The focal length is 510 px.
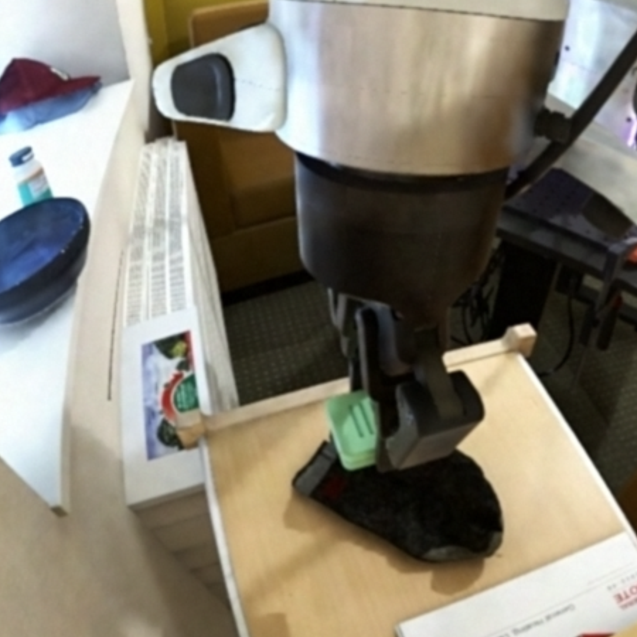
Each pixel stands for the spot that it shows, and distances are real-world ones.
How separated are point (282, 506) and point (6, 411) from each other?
28.2 cm

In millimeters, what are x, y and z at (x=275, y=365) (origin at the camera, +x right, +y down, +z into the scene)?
(-125, 134, 1479)

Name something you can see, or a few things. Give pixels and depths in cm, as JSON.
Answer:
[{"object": "blue bowl", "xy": [51, 230], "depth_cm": 59.7}, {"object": "maroon cap", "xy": [12, 84], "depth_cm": 100.3}]

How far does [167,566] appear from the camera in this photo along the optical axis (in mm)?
585

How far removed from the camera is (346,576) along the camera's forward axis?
0.364m

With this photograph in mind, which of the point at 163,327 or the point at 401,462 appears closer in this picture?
the point at 401,462

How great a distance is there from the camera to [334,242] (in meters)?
0.169

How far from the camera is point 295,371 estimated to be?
1.457 m

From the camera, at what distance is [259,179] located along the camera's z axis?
4.705 feet

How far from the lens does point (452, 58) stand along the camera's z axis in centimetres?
11.1

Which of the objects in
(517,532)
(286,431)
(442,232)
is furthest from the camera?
(286,431)

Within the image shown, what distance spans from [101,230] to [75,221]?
0.167 meters

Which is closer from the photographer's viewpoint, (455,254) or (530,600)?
(455,254)

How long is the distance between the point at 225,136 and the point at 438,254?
1.693 metres

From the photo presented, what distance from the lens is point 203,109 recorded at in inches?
6.49

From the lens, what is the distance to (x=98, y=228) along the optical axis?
72.7 centimetres

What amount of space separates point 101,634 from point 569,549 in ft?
1.311

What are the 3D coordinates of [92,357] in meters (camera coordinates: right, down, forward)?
(-0.270, 0.034, 0.573)
